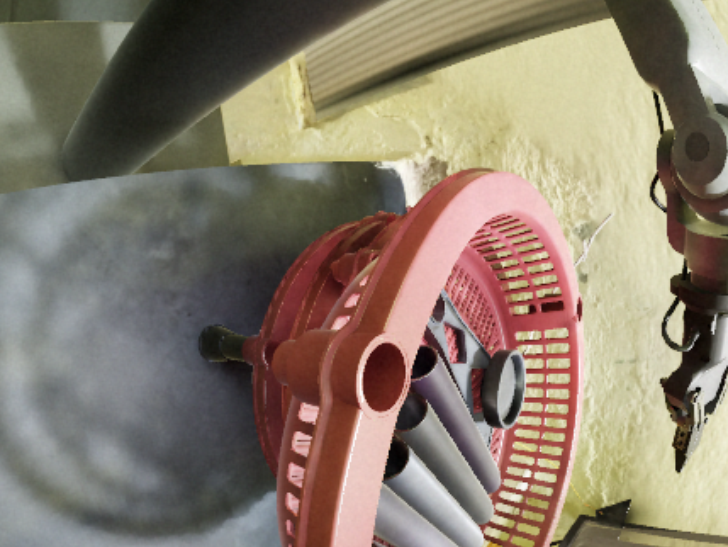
The lateral and vertical move bringing the gripper in line with the black round cap at pixel 496,391 is 0.104m right and 0.035m up.
Compared with the fingertips, the dark tube at pixel 396,512 sits off to the side by 0.029m right.
The axial distance from the jaws to the black round cap at pixel 496,391 is 0.110m.
Projected onto the approach axis, the distance from the fingertips to the dark tube at pixel 396,512 comes to 0.046m.
